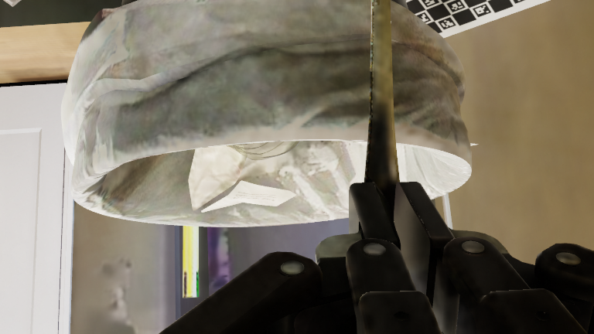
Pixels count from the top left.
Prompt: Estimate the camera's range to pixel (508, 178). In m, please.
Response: approximately 0.961 m

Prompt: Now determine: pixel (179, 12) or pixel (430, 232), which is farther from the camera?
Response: pixel (179, 12)

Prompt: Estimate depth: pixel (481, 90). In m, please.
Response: approximately 1.068 m

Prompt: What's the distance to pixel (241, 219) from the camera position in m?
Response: approximately 0.534 m

